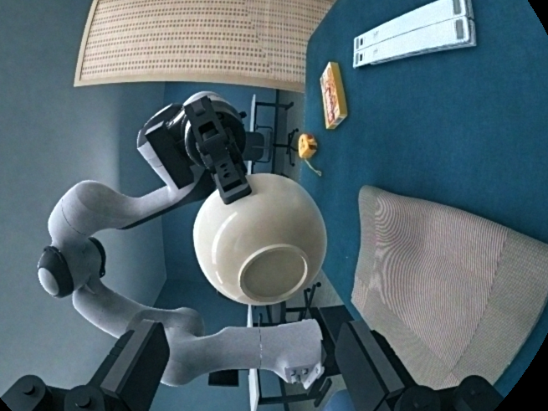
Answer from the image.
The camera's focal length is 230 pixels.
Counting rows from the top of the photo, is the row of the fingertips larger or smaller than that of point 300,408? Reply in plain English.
The row number is smaller for the fingertips.
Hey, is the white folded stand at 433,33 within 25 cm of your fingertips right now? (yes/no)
No.
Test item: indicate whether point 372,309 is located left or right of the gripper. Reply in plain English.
It's right for point 372,309.
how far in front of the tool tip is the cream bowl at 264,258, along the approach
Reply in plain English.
Something like 7.3 cm.
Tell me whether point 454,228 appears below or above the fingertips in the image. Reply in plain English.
Point 454,228 appears above the fingertips in the image.
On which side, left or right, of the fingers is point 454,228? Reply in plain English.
The answer is right.
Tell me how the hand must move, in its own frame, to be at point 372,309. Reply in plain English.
It's 19.0 cm right, 16.2 cm down and 19.7 cm forward in the gripper's frame.
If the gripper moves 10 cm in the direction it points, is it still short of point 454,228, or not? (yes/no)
No.
